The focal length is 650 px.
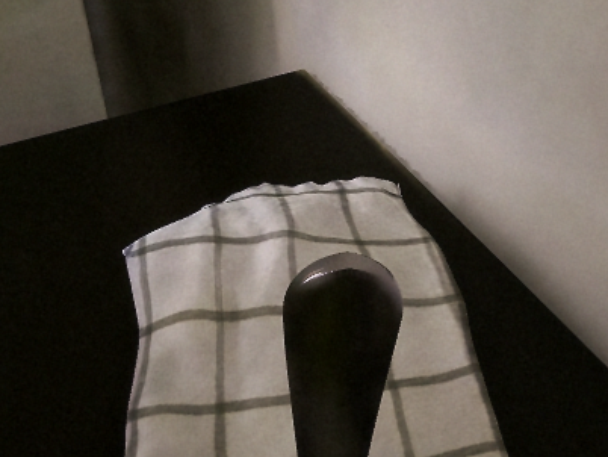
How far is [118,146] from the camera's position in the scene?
420mm

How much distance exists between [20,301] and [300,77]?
26.4cm

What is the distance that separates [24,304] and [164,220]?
8.7cm

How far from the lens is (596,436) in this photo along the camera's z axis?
280mm

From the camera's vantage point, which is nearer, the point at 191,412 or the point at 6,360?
the point at 191,412

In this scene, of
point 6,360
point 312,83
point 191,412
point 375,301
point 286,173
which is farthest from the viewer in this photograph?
point 312,83

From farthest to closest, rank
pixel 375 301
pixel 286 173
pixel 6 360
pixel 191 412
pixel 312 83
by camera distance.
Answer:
pixel 312 83
pixel 286 173
pixel 6 360
pixel 191 412
pixel 375 301

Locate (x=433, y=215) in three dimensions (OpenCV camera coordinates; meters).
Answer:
(0.076, -0.008, 0.379)

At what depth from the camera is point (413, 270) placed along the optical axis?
313 millimetres

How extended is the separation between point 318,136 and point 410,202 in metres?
0.084

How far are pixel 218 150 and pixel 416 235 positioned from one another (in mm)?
154

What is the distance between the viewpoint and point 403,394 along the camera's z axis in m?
0.268

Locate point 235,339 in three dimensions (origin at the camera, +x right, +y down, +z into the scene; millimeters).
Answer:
(-30, 48, 282)

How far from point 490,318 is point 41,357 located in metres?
0.217

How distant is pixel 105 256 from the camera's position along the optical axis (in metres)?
0.348

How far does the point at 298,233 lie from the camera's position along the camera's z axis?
311 millimetres

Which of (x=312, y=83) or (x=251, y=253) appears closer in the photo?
(x=251, y=253)

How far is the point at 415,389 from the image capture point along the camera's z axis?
26.9 cm

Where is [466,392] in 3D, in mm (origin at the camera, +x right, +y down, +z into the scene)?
(65, 66, 263)

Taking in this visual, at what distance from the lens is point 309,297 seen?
0.075m

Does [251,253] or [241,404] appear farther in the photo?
[251,253]

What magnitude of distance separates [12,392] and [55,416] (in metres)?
0.025

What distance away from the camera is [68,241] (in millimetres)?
355
